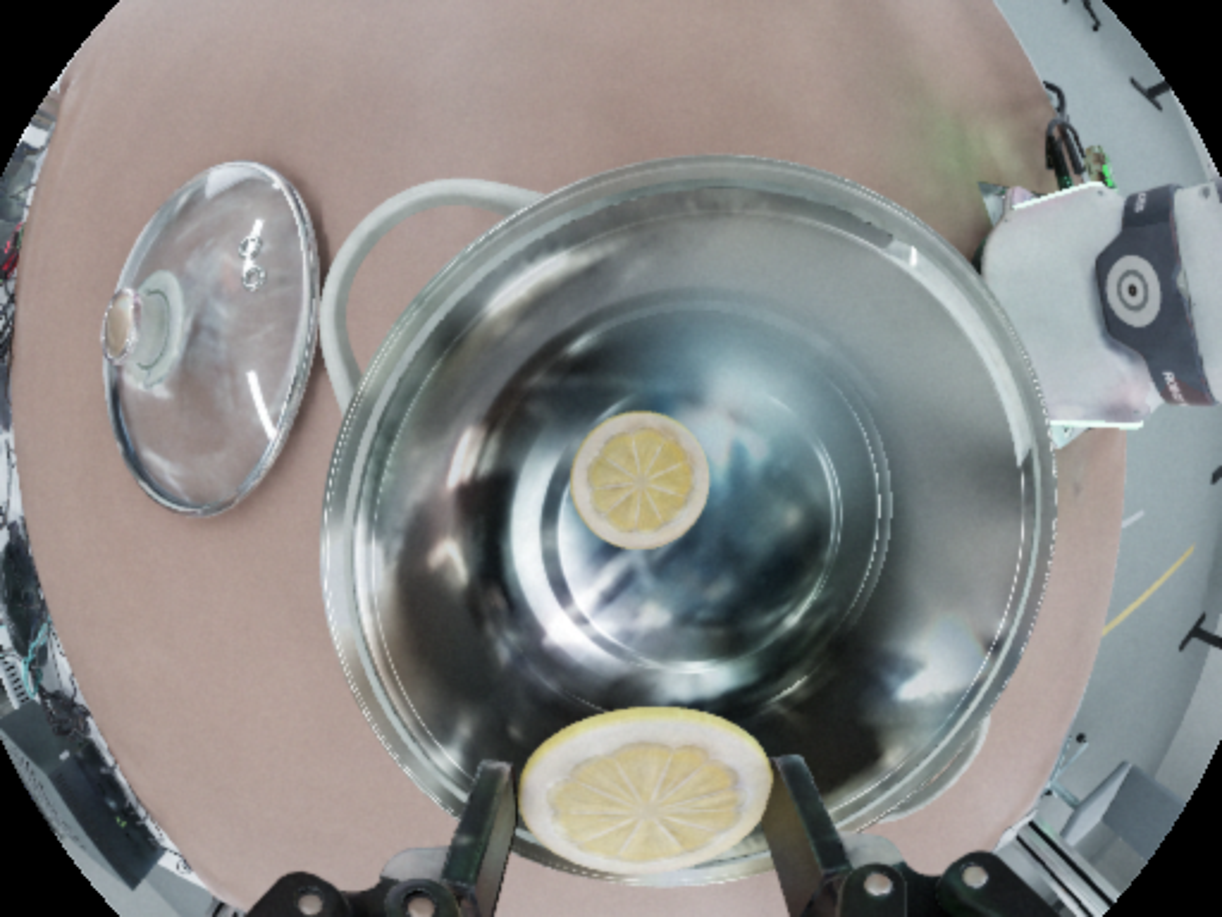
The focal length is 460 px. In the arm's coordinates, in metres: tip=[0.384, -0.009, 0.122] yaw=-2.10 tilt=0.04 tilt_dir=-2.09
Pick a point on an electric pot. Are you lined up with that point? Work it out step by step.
Electric pot: at (788, 364)
Where the gripper would land: (621, 610)
Gap right in the image ≈ 0.075 m
Gap up in the image ≈ 0.110 m
Image right, in the arm's axes = (cos(yaw), sin(yaw)) = (cos(-2.10), sin(-2.10)) = (-0.505, -0.863)
Image up, in the arm's axes = (-sin(yaw), cos(yaw)) = (0.863, -0.505)
Move = gap right · image right + gap up · image up = 0.075 · (-0.505, -0.863) + 0.110 · (0.863, -0.505) = (0.057, -0.120) m
New position = tip + move = (0.384, -0.009) + (0.057, -0.120) = (0.441, -0.129) m
Length of the move = √(0.057² + (-0.120)²) = 0.133 m
Lined up (within 0.02 m)? 0.133 ≥ 0.02, so no
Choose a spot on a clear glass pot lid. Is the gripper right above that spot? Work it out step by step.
Clear glass pot lid: at (237, 388)
Where the gripper would land: (621, 610)
Gap right in the image ≈ -0.207 m
Gap up in the image ≈ 0.107 m
Image right, in the arm's axes = (cos(yaw), sin(yaw)) = (cos(-2.10), sin(-2.10)) = (-0.505, -0.863)
Image up, in the arm's axes = (-sin(yaw), cos(yaw)) = (0.863, -0.505)
Move = gap right · image right + gap up · image up = -0.207 · (-0.505, -0.863) + 0.107 · (0.863, -0.505) = (0.197, 0.125) m
New position = tip + move = (0.384, -0.009) + (0.197, 0.125) = (0.581, 0.116) m
Length of the move = √(0.197² + 0.125²) = 0.233 m
Lined up (within 0.02 m)? 0.233 ≥ 0.02, so no
